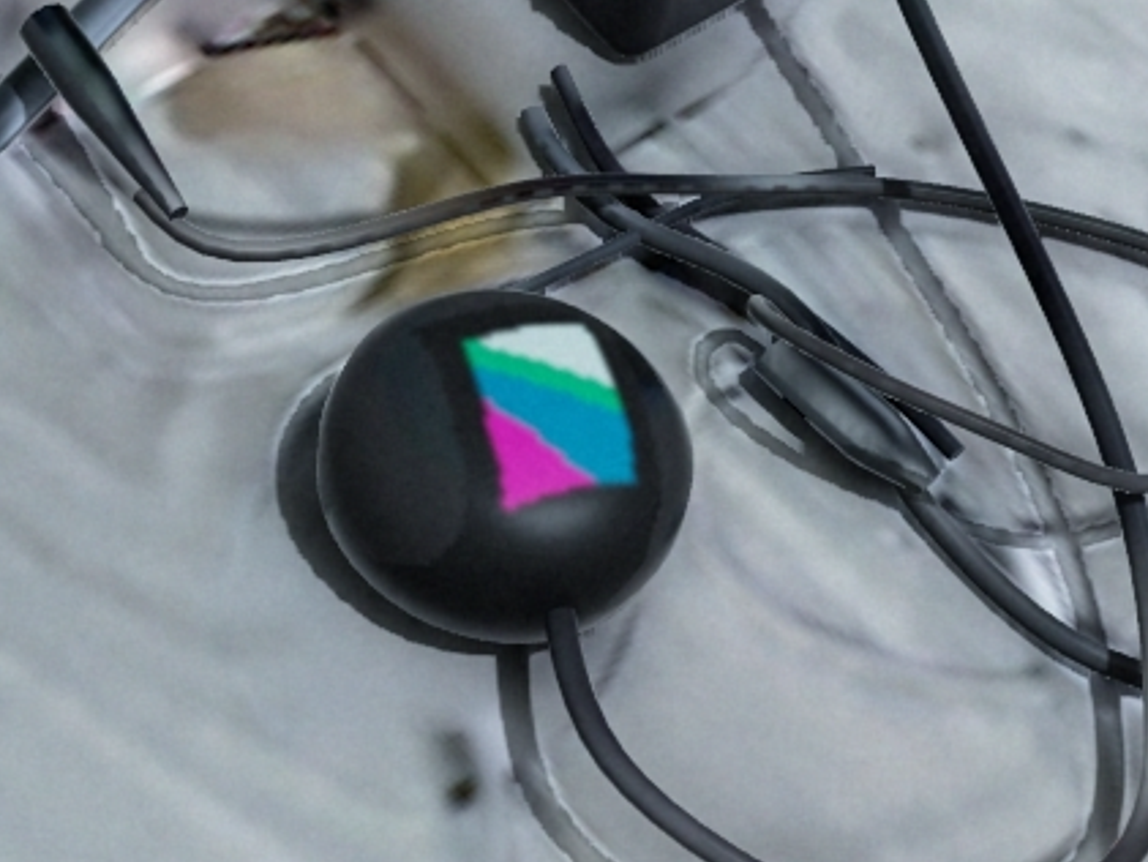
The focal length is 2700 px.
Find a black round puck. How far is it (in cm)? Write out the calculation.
Pixel: (467, 525)
Endpoints: (324, 405), (681, 524)
Apparent span = √((681 - 324)² + (524 - 405)²) = 376 px
True span ≈ 5.4 cm
Distance from the camera = focal length · true span / apparent span = 2700 · 5.4 / 376 = 38.8 cm
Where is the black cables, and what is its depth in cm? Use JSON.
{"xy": [835, 383], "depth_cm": 42.4}
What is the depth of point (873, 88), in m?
0.47
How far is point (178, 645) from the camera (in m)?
0.39
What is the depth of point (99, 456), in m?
0.40
